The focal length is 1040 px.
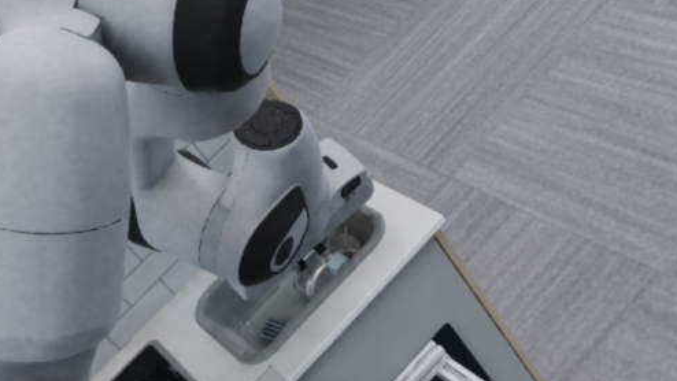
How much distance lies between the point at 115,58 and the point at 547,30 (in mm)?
2009

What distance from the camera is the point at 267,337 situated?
131.7 cm

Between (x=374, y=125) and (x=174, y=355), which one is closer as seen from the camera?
(x=174, y=355)

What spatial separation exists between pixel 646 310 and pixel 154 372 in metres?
0.94

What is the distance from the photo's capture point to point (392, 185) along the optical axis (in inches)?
95.80

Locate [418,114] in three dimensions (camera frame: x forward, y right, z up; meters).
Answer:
(2.571, 0.197, 0.187)

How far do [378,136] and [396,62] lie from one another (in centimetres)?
28.4

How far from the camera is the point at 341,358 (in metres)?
1.21

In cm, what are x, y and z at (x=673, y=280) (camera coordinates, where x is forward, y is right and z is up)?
(184.9, 58.9, -15.8)

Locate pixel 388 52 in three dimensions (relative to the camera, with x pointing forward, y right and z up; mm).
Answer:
(2834, 136, 374)

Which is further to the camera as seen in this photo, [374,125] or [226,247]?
[374,125]

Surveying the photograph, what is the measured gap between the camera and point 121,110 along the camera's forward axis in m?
0.63

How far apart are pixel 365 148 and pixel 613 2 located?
0.69 metres

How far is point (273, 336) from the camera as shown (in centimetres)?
132.3

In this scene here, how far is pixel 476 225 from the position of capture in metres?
2.20

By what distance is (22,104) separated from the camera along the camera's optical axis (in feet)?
1.93

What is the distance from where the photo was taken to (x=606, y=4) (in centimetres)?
248.5

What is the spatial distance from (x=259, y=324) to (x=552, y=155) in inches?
41.89

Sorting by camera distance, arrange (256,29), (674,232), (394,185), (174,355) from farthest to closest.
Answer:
(394,185) > (674,232) > (174,355) > (256,29)

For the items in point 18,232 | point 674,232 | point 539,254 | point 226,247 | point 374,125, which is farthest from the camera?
point 374,125

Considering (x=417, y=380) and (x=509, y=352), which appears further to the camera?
(x=509, y=352)

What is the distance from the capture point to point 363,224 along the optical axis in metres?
1.30

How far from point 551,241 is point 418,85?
0.73 metres
